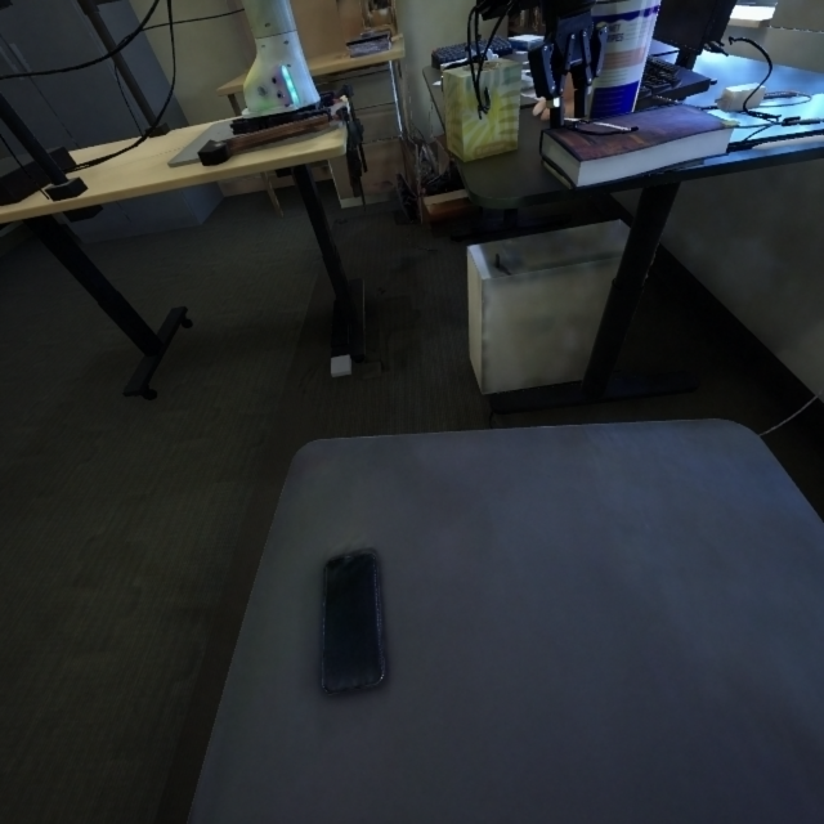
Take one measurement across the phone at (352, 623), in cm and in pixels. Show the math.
Real size: about 8.3 cm
Edges: (321, 623), (382, 623)
Size in the image = 382 - 321 = 61 px
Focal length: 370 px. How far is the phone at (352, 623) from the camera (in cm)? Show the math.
Distance = focal length * real size / size in the image = 370 * 8.3 / 61 = 50.3 cm
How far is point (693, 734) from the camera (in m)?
0.38
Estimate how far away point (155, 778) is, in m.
0.75
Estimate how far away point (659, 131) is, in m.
0.55
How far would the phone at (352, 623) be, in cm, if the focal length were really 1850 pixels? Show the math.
Distance = focal length * real size / size in the image = 1850 * 8.3 / 61 = 251.7 cm
